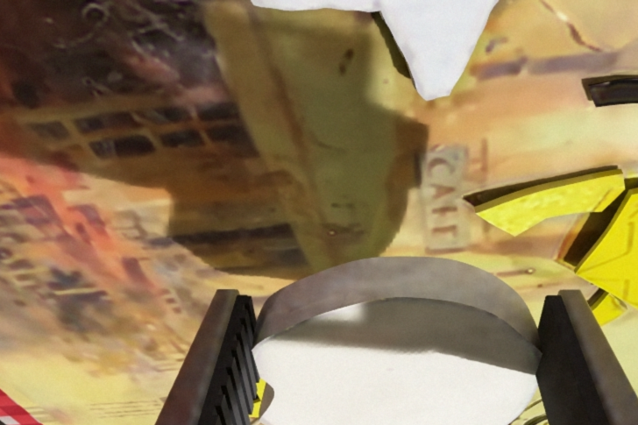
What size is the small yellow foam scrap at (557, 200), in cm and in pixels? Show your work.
Physical span: about 4.0 cm
Edges: (488, 221), (623, 182)
Apparent span = sqrt((623 - 488)^2 + (221 - 182)^2) = 141 px
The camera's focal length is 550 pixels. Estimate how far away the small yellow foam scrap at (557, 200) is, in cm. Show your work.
Distance from the camera = focal length * physical span / apparent span = 550 * 4.0 / 141 = 15.6 cm
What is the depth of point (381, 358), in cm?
11.9
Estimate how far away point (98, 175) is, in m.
0.161
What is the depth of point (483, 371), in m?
0.123
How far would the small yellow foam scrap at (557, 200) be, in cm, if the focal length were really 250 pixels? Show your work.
Distance from the camera = focal length * physical span / apparent span = 250 * 4.0 / 141 = 7.1 cm
